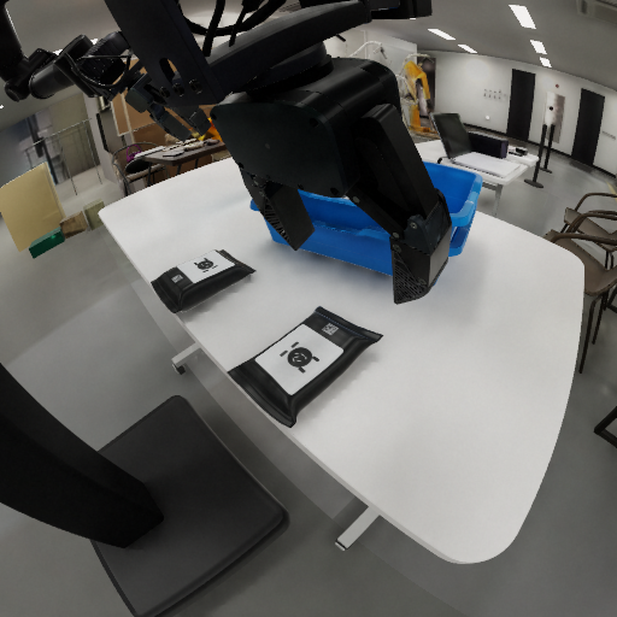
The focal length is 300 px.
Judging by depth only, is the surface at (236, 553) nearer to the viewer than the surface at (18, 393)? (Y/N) N
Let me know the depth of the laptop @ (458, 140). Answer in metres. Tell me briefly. The depth of the laptop @ (458, 140) is 1.169m.
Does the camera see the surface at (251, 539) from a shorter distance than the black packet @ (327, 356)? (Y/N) N
